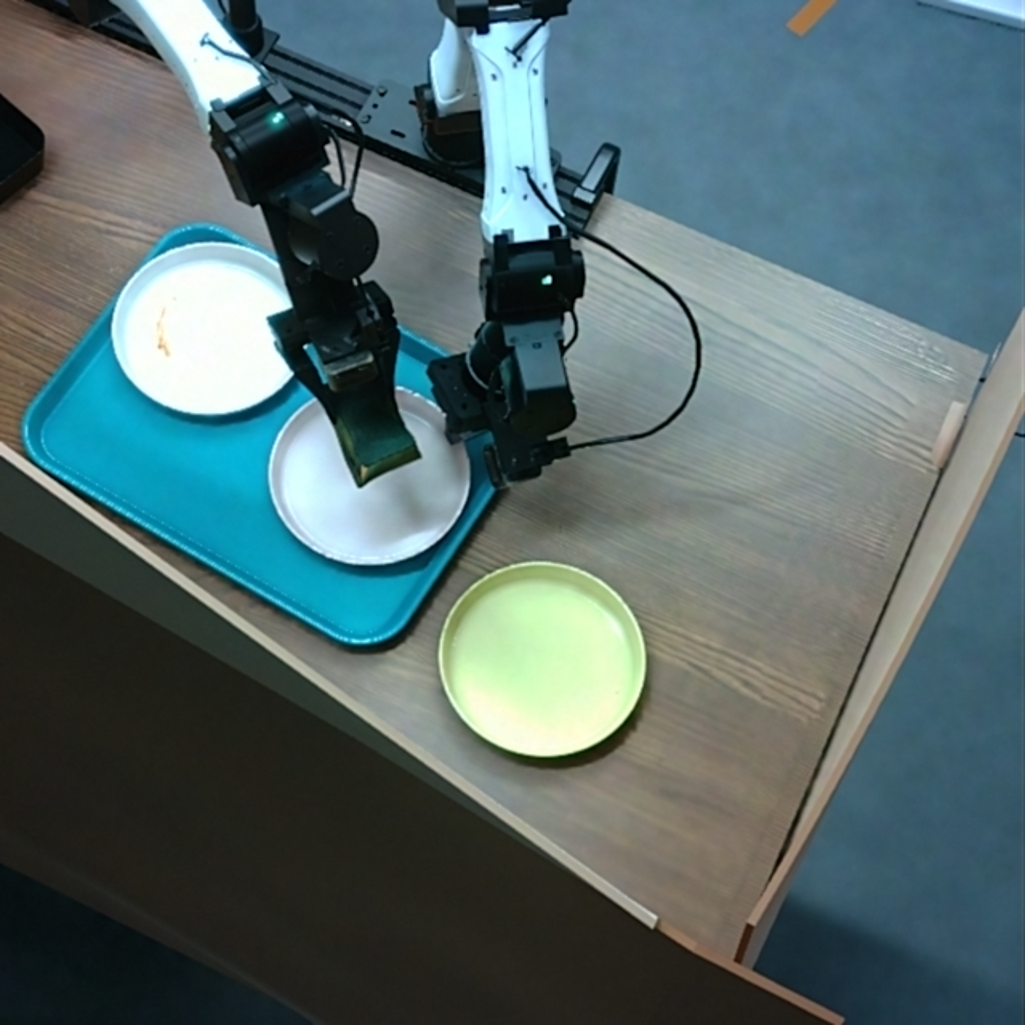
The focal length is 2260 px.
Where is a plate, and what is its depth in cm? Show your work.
Pixel: (524, 695)
Edges: (470, 587), (613, 730)
Apparent span = √((613 - 470)² + (730 - 587)²) = 202 px
Actual span ≈ 18.1 cm
Depth = focal length × actual span / apparent span = 2260 × 18.1 / 202 = 202.5 cm
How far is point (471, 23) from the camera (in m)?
1.78
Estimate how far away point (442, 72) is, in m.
2.04
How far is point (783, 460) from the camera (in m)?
2.13
